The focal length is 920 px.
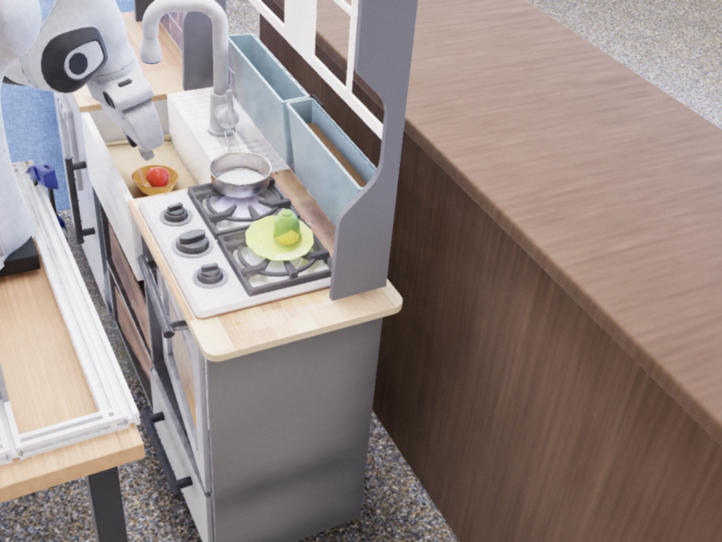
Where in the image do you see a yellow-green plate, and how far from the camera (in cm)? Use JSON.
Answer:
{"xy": [272, 251], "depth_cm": 130.0}

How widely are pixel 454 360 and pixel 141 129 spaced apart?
0.612 m

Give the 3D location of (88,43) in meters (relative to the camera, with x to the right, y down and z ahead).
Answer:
(-0.396, -0.332, 1.336)

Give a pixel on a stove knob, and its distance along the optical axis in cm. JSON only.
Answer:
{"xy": [194, 238], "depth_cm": 131.4}

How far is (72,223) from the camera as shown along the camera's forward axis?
2.269 meters

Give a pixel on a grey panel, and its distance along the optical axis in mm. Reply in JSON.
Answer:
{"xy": [201, 510], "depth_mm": 1483}

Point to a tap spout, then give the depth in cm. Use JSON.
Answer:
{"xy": [220, 38], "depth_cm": 150.7}

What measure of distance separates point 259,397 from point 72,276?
0.312m

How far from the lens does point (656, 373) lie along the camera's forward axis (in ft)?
3.312

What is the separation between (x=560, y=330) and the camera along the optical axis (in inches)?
46.60

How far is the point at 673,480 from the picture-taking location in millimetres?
1048

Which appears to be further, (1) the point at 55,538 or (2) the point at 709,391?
(1) the point at 55,538

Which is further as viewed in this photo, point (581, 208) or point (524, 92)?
point (524, 92)

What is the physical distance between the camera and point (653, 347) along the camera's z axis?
102.4 centimetres

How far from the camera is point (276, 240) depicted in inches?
51.88

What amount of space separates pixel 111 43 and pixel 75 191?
1.614 feet

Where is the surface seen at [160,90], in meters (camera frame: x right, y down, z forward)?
(-0.377, -0.340, 1.727)

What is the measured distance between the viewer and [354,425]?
146.9 centimetres

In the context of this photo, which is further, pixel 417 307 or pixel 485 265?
pixel 417 307

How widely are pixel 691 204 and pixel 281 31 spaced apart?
667mm

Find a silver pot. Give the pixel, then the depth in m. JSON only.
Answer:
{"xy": [255, 168], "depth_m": 1.467}

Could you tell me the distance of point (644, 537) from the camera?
44.15 inches
